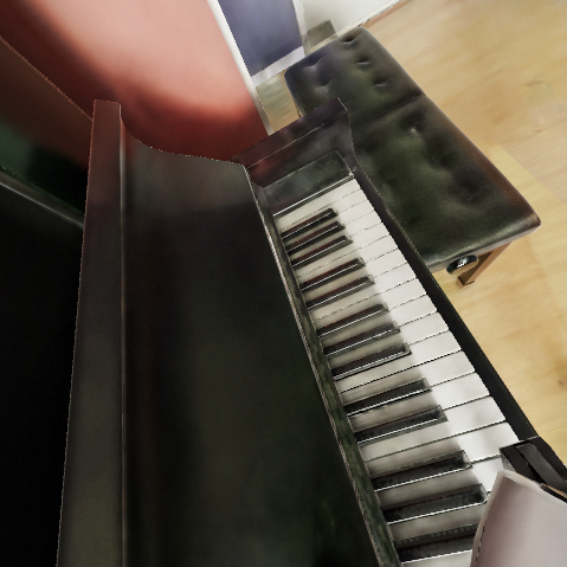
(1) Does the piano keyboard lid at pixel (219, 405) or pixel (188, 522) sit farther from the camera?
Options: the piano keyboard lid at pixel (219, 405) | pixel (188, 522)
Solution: the piano keyboard lid at pixel (219, 405)
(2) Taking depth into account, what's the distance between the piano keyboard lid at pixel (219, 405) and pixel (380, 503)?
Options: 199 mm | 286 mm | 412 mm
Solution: 199 mm
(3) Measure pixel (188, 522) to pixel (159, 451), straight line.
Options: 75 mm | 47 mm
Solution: 47 mm
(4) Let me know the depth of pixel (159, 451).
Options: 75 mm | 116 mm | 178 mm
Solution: 178 mm
